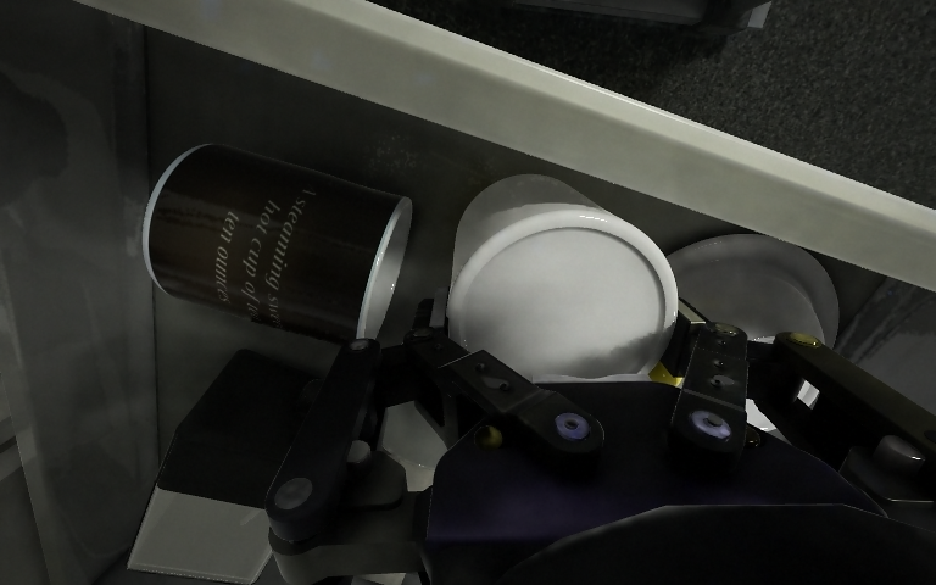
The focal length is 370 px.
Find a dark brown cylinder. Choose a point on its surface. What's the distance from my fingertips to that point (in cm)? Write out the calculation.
Where the fingertips would meet: at (540, 295), depth: about 16.9 cm
Dark brown cylinder: at (211, 239), depth: about 15.8 cm
Ahead = object depth - fingertip depth = 15.8 - 16.9 = -1.1 cm
Right of the fingertips: about -14.2 cm
Down from the fingertips: about -2.4 cm
Distance = sqrt(ahead^2 + right^2 + down^2) = sqrt((-1.1)^2 + (-14.2)^2 + (-2.4)^2) = 14.4 cm
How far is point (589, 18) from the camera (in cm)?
77.0
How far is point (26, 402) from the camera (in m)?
0.215
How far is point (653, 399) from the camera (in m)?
0.085
